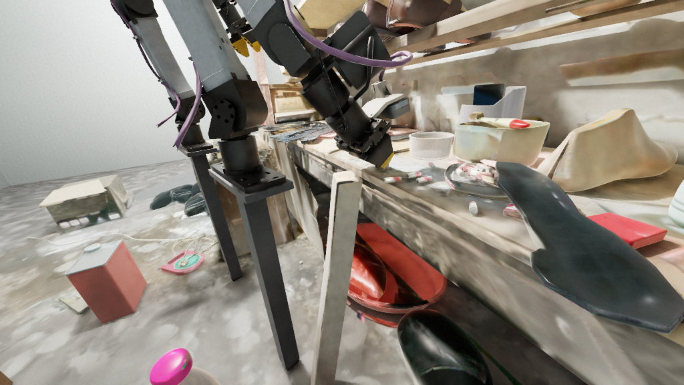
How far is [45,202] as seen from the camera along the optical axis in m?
1.249

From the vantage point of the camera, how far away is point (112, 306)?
785 mm

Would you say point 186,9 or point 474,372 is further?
point 474,372

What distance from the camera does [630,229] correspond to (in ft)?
0.638

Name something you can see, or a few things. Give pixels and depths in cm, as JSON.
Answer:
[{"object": "light grey bowl", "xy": [431, 150], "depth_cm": 45.0}, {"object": "wooden block", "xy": [347, 181], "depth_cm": 39.7}, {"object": "red tin", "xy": [105, 295], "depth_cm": 76.5}, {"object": "beige box", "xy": [97, 193], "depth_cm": 133.9}]

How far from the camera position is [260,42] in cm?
29.5

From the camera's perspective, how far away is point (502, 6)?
33.8cm

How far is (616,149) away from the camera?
28.4 centimetres

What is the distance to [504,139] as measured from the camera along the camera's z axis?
1.149 ft

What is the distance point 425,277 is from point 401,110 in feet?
2.385

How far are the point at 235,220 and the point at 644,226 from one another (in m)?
1.104

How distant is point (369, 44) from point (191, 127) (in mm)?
662

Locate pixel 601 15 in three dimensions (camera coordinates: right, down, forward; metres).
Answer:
(0.398, -0.272, 0.346)

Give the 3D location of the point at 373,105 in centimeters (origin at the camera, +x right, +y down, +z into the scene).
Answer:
(5.2, -14.5, 37.7)

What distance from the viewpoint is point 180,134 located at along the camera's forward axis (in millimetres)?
276

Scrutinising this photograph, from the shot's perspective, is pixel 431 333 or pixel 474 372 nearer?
pixel 474 372

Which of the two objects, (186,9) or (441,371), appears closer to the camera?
(186,9)

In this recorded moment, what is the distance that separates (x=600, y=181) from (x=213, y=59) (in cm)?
54.2
